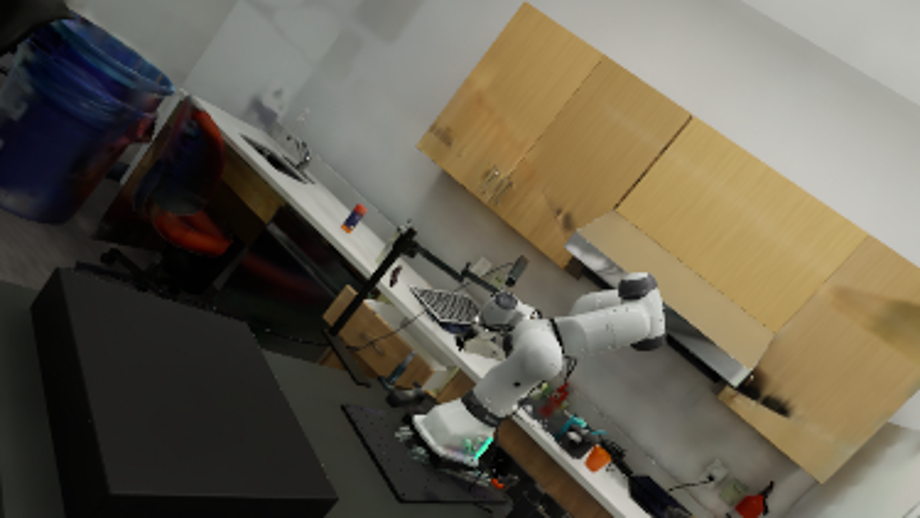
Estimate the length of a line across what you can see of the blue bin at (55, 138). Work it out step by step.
True size ≈ 98.5 cm
Endpoints: (11, 213), (116, 37)
Apparent size = √((116 - 11)² + (213 - 37)²) = 205 px
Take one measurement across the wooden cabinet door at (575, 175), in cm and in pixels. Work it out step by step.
True size ≈ 77.2 cm
Endpoints: (526, 238), (649, 83)
Apparent size = √((649 - 526)² + (238 - 83)²) = 198 px
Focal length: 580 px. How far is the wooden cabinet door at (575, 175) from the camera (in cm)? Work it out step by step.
Distance from the camera = focal length · true size / apparent size = 580 · 77.2 / 198 = 226.1 cm
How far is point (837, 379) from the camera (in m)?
2.005
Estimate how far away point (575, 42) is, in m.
2.382
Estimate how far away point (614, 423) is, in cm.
258.0
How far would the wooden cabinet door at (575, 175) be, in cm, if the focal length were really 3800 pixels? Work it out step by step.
Distance from the camera = focal length · true size / apparent size = 3800 · 77.2 / 198 = 1481.6 cm
